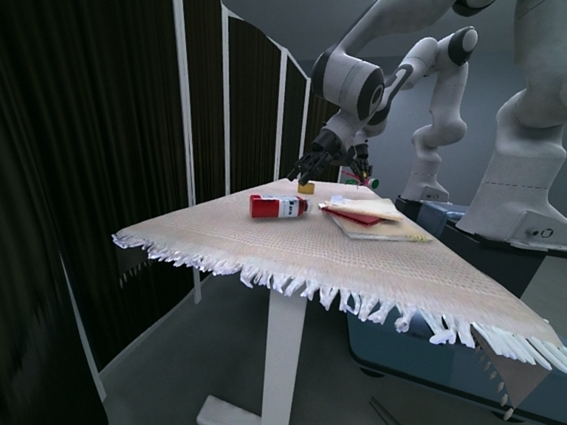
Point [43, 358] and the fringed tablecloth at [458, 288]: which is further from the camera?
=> point [43, 358]
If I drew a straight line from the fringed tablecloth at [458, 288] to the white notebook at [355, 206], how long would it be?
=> 33.4 cm
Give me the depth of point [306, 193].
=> 88.7 cm
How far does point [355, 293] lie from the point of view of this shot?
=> 23.5 cm
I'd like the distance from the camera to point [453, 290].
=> 25.3 cm
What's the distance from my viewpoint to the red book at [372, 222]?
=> 47.0 cm
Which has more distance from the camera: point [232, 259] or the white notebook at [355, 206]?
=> the white notebook at [355, 206]
